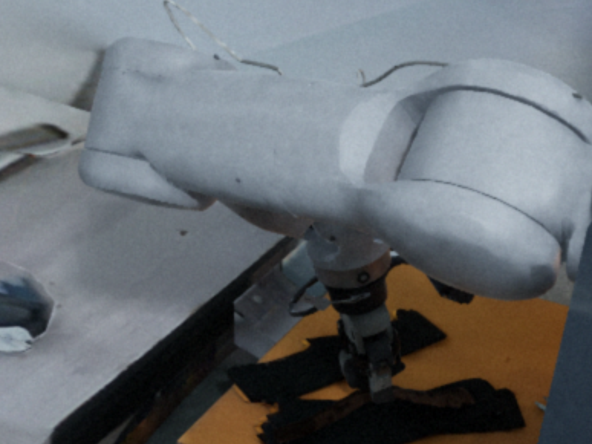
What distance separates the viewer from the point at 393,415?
146.0cm

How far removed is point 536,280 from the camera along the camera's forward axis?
80.4 centimetres

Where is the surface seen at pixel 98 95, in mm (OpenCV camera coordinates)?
(-138, -89, 1006)

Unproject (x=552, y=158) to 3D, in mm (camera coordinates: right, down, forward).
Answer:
(148, -37, 793)

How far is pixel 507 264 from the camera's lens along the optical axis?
79.1 cm

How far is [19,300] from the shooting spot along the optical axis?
5.330ft

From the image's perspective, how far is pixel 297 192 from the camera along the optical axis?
888 mm

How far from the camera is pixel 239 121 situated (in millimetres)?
908

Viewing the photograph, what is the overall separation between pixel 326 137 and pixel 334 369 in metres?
0.70

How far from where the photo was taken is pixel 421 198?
79.4 centimetres

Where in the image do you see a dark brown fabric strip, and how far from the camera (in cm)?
[280,434], 143.1 cm

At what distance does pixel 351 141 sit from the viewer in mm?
862
